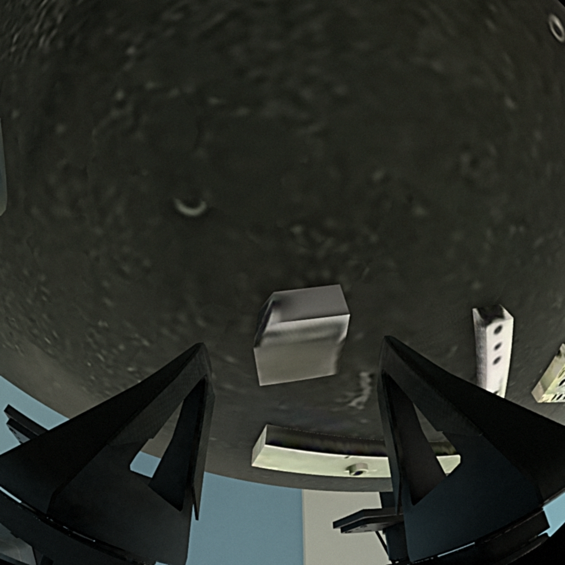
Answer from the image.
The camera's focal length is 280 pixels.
1. The long white bar at 355,460, the narrow white bracket at 495,327: which is nearer to the fingertips? Tell me briefly.
Looks like the narrow white bracket.
2. The point at 563,384, the point at 332,449: which is nearer to the fingertips? Tell me briefly.
Looks like the point at 332,449.
3. How much farther forward along the approach axis is the point at 30,431 than the fingertips? Tell me briefly.
Around 0.6 cm to go.
4. Horizontal and vertical move so the jaws point at the point at 30,431? Answer in a sentence.
It needs 28.6 cm to the left and 16.5 cm down.
